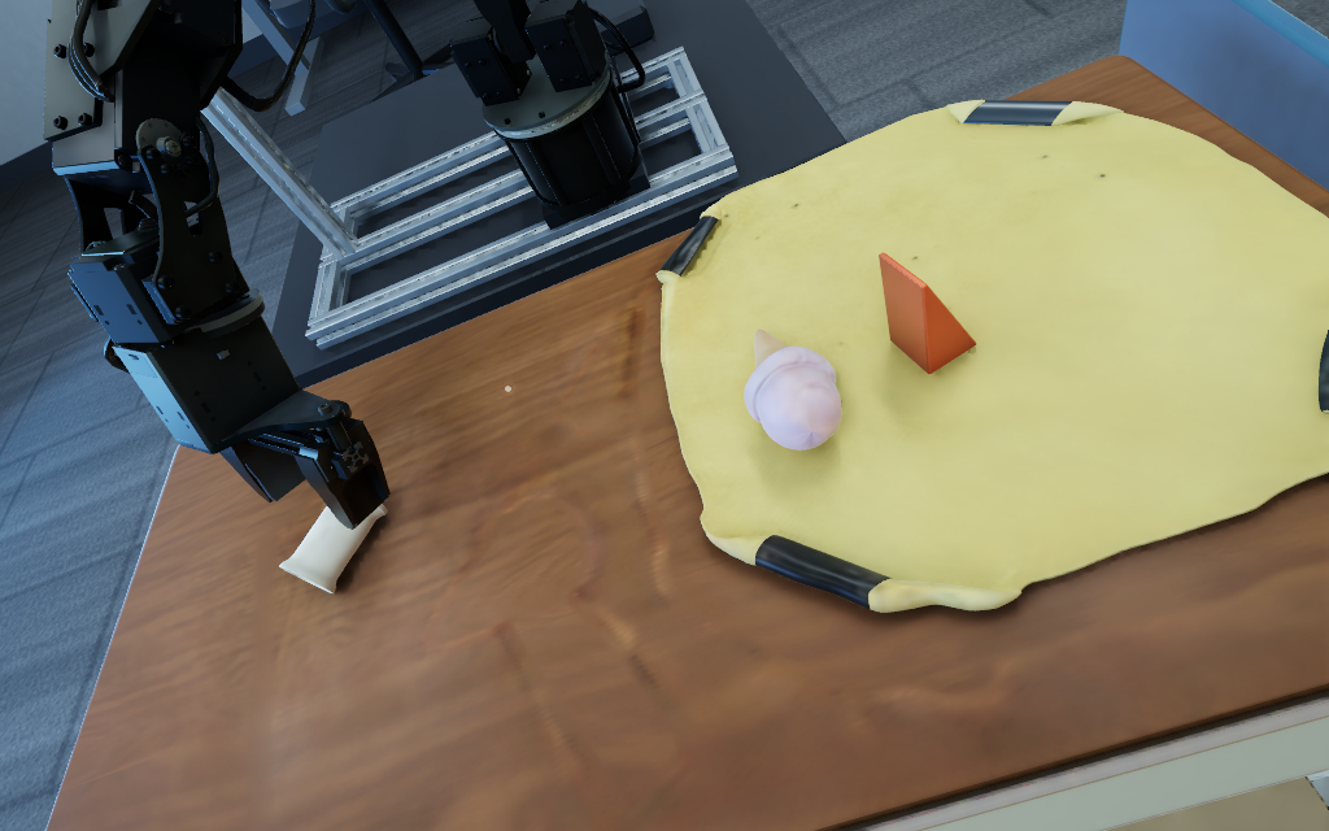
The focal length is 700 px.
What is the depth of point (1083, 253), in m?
0.334
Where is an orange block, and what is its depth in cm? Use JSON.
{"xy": [938, 342], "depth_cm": 30.8}
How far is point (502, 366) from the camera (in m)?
0.430
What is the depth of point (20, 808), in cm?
126.2
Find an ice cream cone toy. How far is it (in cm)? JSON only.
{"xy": [778, 387], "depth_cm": 29.8}
